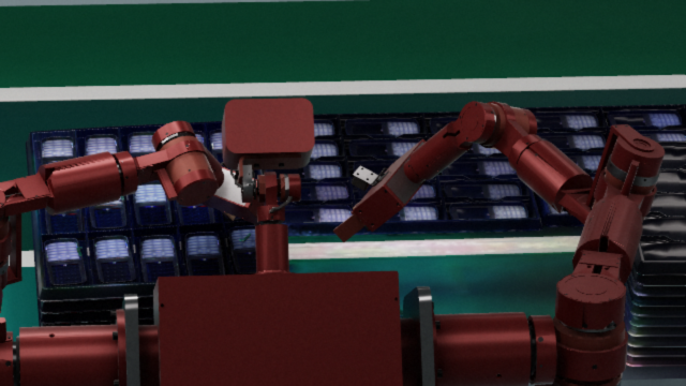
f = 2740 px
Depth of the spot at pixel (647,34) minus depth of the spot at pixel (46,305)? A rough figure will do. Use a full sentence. The depth of the spot at pixel (647,34) minus the depth of the spot at pixel (46,305) comes out to 3 feet.
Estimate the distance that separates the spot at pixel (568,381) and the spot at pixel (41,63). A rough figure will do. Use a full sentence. From the spot at pixel (568,381) to the spot at pixel (41,63) it is 5 feet.
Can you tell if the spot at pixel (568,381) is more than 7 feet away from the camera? yes
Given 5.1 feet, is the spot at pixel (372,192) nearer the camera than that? no
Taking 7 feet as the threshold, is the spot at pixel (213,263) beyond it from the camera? yes
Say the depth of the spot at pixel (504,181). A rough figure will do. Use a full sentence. The camera is separated from the spot at pixel (504,181) by 14 feet.
